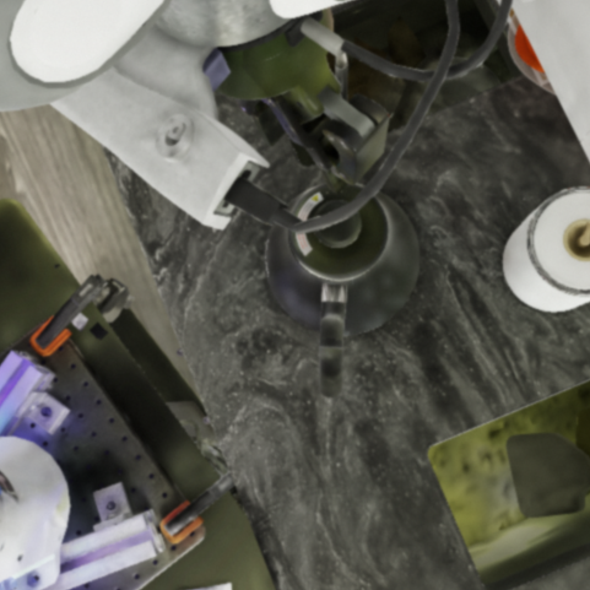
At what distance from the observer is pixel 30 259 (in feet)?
3.400

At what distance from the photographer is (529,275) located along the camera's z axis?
2.511 feet

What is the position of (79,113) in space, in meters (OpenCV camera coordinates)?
(-0.098, -0.083, 0.398)

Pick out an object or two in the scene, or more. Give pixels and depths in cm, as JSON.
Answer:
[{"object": "black kettle", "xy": [361, 293], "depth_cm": 76.4}]

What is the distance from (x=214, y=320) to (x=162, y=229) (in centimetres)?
10.7

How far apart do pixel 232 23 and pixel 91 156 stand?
1.504 meters

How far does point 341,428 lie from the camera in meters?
0.861

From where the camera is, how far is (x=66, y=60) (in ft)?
0.950

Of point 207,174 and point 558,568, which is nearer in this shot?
point 207,174

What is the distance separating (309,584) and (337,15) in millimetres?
569

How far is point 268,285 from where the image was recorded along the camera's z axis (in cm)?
88.2

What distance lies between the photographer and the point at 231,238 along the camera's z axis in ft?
2.922

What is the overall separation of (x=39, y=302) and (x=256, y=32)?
719 mm

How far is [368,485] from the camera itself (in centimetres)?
85.4

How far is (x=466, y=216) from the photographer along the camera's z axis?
875 millimetres

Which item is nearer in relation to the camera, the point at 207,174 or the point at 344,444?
the point at 207,174

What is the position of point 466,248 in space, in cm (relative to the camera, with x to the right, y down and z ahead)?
(16.8, -4.6, 87.1)

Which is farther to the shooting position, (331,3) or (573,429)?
(573,429)
